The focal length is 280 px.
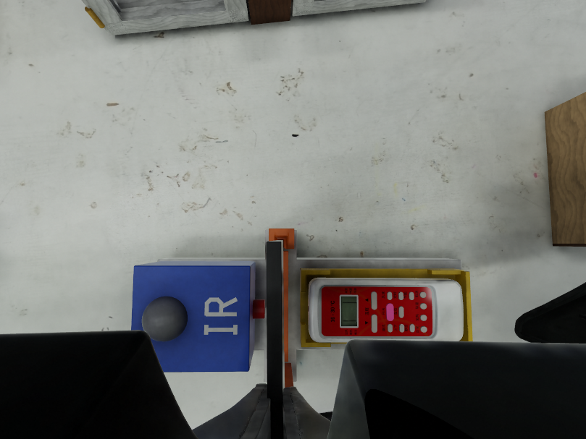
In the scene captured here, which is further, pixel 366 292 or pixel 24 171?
pixel 24 171

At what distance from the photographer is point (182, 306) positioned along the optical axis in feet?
0.698

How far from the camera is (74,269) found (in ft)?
0.941

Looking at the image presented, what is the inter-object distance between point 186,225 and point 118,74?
0.599 ft

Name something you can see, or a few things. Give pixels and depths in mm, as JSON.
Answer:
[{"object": "pane", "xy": [278, 286], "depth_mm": 91}]

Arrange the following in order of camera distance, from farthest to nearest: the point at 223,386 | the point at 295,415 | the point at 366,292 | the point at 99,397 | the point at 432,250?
the point at 432,250
the point at 223,386
the point at 366,292
the point at 295,415
the point at 99,397

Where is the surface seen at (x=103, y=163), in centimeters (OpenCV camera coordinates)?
(-20.1, -5.9, 29.7)

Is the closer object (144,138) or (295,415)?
(295,415)

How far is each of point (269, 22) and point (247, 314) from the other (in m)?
0.311

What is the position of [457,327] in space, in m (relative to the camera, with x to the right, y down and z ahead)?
(0.141, 0.094, 0.248)

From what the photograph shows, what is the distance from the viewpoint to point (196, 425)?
281mm

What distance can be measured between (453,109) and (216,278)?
30.9 cm

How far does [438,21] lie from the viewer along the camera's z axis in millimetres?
330

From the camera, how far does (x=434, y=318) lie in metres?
0.248

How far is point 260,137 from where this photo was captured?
0.308m

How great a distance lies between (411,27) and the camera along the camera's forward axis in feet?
1.075

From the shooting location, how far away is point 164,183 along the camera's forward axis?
299 mm

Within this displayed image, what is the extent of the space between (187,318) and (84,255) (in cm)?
16.0
